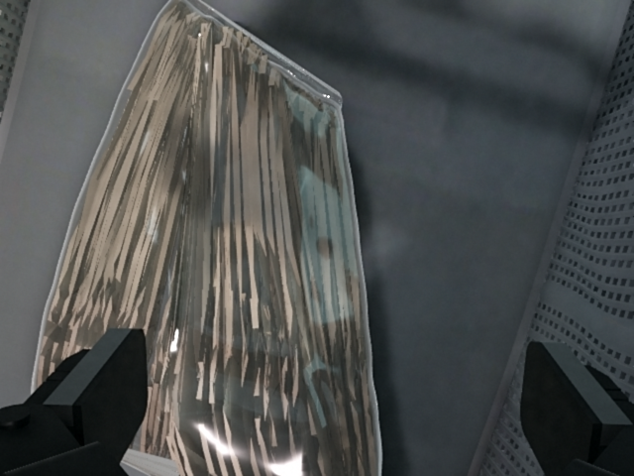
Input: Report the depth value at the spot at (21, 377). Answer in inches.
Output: ~12.3 in
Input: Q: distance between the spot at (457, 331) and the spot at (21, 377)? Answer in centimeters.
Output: ~21.0 cm
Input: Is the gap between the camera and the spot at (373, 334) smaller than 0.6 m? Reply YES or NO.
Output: YES
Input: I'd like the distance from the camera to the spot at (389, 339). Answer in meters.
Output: ~0.307 m
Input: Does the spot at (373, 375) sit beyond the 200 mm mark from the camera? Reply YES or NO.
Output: YES
